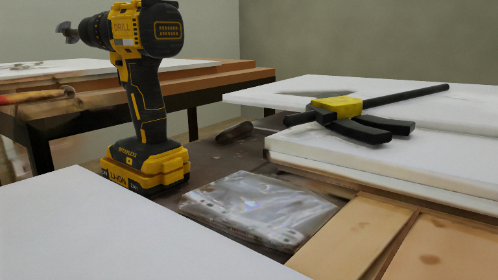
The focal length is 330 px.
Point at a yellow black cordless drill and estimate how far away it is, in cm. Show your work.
Location: (149, 172)
Edge pixels: (112, 5), (172, 188)
Size in pixels = sqrt((172 - 112)^2 + (188 - 5)^2) = 193 px
True size ≈ 22.4 cm
Depth = focal length * true size / size in pixels = 330 * 22.4 / 193 = 38.3 cm
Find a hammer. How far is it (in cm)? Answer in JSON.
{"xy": [31, 98], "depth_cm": 80.8}
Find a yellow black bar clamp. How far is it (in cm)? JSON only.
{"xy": [366, 128], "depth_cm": 40.6}
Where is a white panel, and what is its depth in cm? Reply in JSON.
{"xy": [385, 182], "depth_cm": 35.6}
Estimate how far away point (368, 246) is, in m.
0.29
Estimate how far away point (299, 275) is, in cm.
23.5
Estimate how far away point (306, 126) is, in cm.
49.2
